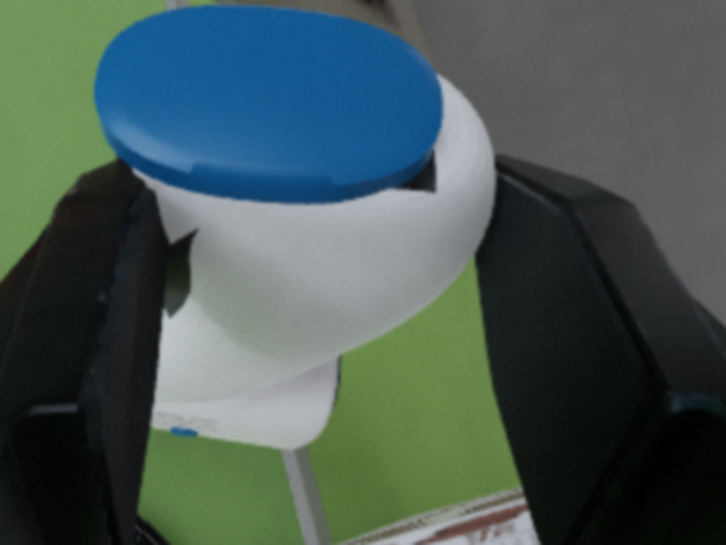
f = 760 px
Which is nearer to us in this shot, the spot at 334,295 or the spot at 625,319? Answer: the spot at 625,319
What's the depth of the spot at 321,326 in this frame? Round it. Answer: 11 cm
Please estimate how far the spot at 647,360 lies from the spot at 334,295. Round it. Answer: 4 cm
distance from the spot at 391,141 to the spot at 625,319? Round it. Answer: 3 cm
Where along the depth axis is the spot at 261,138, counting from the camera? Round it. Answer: 7 cm
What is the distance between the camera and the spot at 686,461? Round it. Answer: 7 cm
